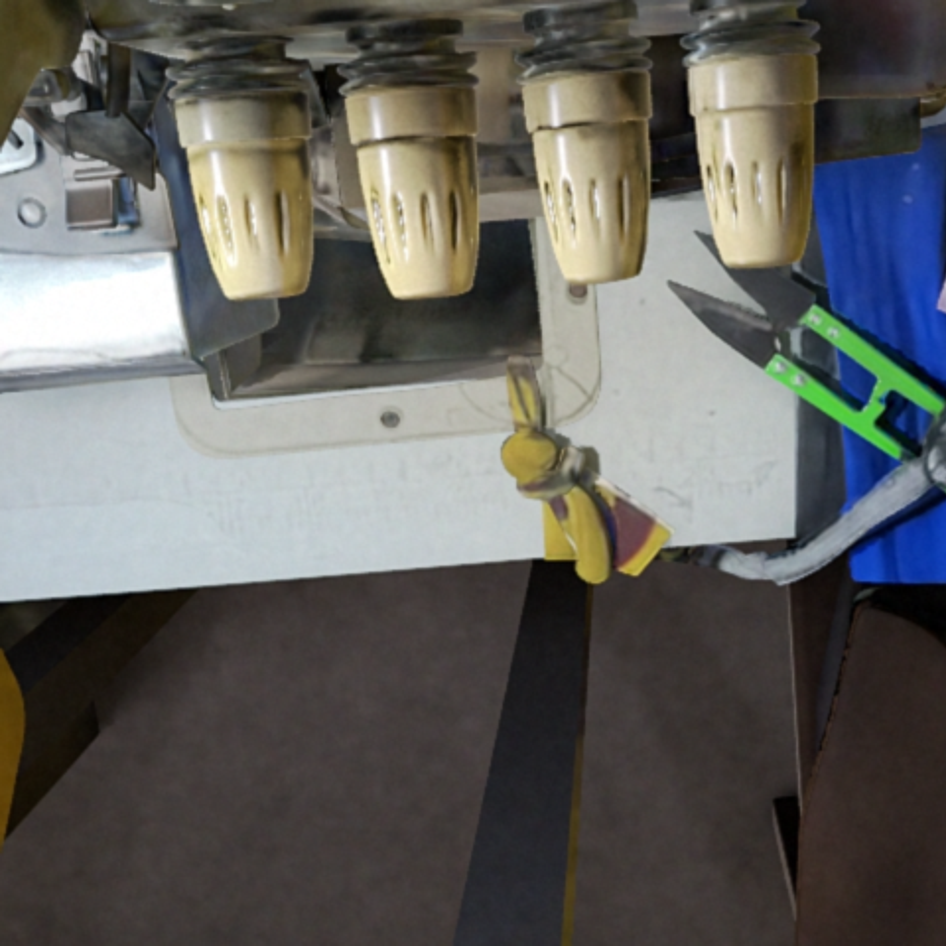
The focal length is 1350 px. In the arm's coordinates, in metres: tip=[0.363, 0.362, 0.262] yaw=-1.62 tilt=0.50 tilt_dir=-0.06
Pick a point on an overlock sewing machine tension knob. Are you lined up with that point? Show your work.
Overlock sewing machine tension knob: at (247, 245)
Where the gripper would land: (614, 277)
Offset right in the image ≈ -0.060 m
Offset up in the image ≈ 0.023 m
Image right, in the arm's axes = (cos(yaw), sin(yaw)) = (cos(-1.62), sin(-1.62)) = (-0.049, -0.999)
Image up, in the arm's axes = (-sin(yaw), cos(yaw)) = (0.999, -0.049)
Move = offset right × image right + offset up × image up = -0.060 × (-0.049, -0.999) + 0.023 × (0.999, -0.049) = (0.026, 0.059) m
Goal = tip + move = (0.363, 0.362) + (0.026, 0.059) = (0.389, 0.421) m
Length of the move = √(0.026² + 0.059²) = 0.064 m
Lined up (within 0.02 m)? 0.064 ≥ 0.02, so no
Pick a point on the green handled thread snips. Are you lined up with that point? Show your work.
Green handled thread snips: at (740, 326)
Where the gripper would land: (614, 277)
Offset right in the image ≈ 0.039 m
Offset up in the image ≈ -0.014 m
Image right, in the arm's axes = (cos(yaw), sin(yaw)) = (cos(-1.62), sin(-1.62)) = (-0.049, -0.999)
Image up, in the arm's axes = (-sin(yaw), cos(yaw)) = (0.999, -0.049)
Move = offset right × image right + offset up × image up = 0.039 × (-0.049, -0.999) + (-0.014) × (0.999, -0.049) = (-0.016, -0.038) m
Goal = tip + move = (0.363, 0.362) + (-0.016, -0.038) = (0.347, 0.324) m
Length of the move = √((-0.016)² + (-0.038)²) = 0.041 m
Lined up (within 0.02 m)? 0.041 ≥ 0.02, so no
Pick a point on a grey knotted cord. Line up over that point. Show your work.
Grey knotted cord: at (909, 479)
Where the gripper would land: (614, 277)
Offset right in the image ≈ 0.089 m
Offset up in the image ≈ -0.059 m
Image right, in the arm's axes = (cos(yaw), sin(yaw)) = (cos(-1.62), sin(-1.62)) = (-0.049, -0.999)
Image up, in the arm's axes = (-sin(yaw), cos(yaw)) = (0.999, -0.049)
Move = offset right × image right + offset up × image up = 0.089 × (-0.049, -0.999) + (-0.059) × (0.999, -0.049) = (-0.063, -0.086) m
Goal = tip + move = (0.363, 0.362) + (-0.063, -0.086) = (0.300, 0.276) m
Length of the move = √((-0.063)² + (-0.086)²) = 0.107 m
Lined up before the move (within 0.02 m)? 0.107 ≥ 0.02, so no
